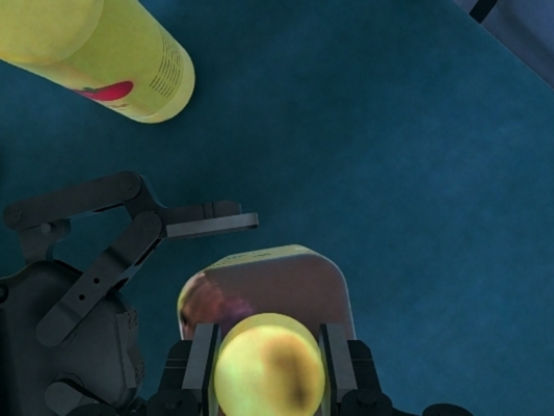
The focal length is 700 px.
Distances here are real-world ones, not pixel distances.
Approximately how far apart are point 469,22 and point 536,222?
13.1 cm

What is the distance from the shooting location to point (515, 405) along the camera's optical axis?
0.431 meters

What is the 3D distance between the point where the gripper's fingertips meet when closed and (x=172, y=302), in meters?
0.254

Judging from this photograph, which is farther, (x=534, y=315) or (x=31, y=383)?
(x=534, y=315)

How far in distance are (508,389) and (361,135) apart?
181 millimetres

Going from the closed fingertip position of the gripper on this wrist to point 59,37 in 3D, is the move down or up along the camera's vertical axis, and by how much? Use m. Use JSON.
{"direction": "up", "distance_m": 0.109}

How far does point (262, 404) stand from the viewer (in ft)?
0.606

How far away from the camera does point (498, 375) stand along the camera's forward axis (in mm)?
432

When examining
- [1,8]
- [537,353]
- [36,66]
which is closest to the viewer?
[1,8]

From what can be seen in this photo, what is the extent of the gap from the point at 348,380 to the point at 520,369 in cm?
29.1

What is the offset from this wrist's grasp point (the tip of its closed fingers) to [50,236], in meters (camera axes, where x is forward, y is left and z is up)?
(0.092, 0.095, 0.033)

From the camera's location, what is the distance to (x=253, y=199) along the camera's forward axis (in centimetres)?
44.7

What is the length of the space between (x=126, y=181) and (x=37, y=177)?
7.70 inches

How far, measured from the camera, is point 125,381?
0.289m

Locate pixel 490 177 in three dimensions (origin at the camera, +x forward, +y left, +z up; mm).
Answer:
(434, -132, 19)

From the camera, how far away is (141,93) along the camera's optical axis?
14.64 inches

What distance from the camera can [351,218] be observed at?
44.1 cm

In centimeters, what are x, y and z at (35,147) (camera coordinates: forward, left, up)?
(46.0, 15.9, 4.0)

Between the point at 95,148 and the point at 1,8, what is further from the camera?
the point at 95,148

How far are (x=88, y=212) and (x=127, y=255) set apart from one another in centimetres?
2.7

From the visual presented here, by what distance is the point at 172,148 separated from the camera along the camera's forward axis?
45.2 centimetres

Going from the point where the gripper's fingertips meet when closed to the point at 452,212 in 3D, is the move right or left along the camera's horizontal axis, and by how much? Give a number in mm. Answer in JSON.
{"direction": "right", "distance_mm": 111}

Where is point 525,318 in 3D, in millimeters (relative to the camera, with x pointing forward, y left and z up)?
(431, -153, -68)

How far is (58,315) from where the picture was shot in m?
0.282

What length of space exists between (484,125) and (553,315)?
0.408 feet

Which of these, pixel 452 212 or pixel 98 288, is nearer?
pixel 98 288

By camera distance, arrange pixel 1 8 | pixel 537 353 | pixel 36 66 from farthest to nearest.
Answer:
pixel 537 353
pixel 36 66
pixel 1 8
